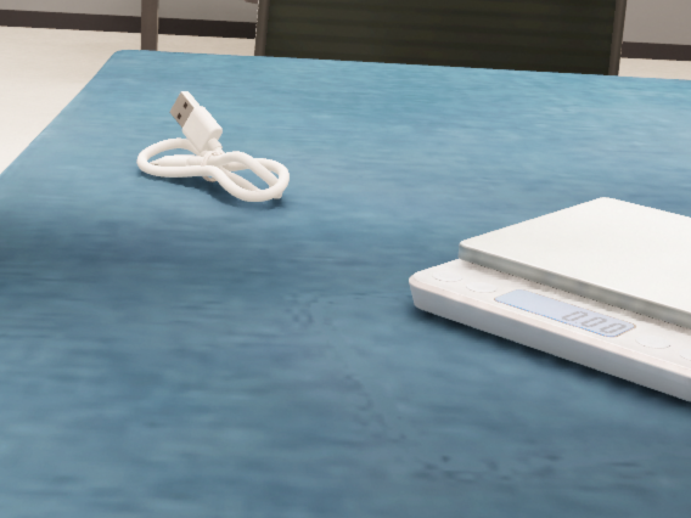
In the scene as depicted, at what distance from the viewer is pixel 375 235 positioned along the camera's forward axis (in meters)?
0.474

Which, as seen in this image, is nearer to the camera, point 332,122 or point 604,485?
point 604,485

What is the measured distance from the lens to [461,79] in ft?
2.700

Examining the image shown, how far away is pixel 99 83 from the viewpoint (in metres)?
0.733

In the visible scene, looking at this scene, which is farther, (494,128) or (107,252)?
(494,128)

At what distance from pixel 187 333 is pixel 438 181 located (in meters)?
0.217

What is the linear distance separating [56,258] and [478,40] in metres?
1.344

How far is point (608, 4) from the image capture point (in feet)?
5.596

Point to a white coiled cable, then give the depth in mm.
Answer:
(201, 131), 529 mm

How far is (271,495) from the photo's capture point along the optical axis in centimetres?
27.9

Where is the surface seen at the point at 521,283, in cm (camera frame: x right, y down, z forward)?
(5.5, 0.8, 39.4)

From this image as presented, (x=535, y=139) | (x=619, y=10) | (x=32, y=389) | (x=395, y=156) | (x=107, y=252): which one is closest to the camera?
(x=32, y=389)

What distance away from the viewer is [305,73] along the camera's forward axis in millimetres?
809

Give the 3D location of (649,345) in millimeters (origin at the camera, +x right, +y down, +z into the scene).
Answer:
(83, 24, 349)

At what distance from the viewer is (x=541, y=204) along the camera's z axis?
531mm

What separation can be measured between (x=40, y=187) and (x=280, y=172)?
0.097 meters

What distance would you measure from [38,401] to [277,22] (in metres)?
1.421

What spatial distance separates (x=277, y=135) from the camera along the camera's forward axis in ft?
2.060
